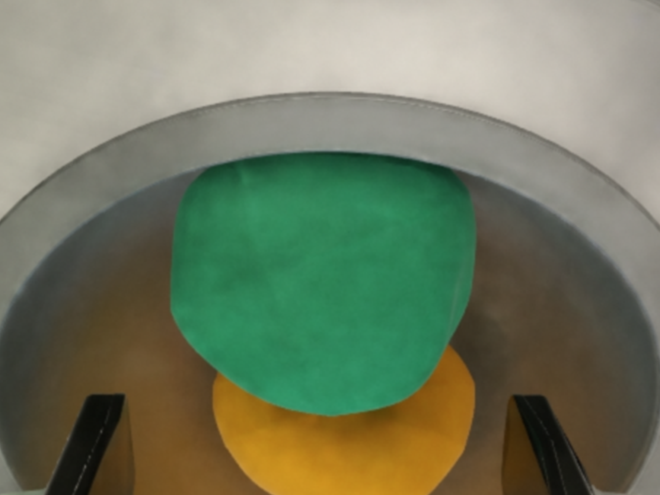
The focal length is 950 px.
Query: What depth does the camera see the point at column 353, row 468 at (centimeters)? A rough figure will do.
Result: 21 cm.
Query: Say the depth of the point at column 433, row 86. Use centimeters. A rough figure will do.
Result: 16 cm.
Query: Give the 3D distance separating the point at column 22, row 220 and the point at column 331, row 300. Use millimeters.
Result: 59 mm.
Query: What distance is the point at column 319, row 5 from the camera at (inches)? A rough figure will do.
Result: 6 in.
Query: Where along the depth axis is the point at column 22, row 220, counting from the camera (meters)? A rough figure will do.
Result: 0.17 m.
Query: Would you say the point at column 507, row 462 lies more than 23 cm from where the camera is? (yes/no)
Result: No.
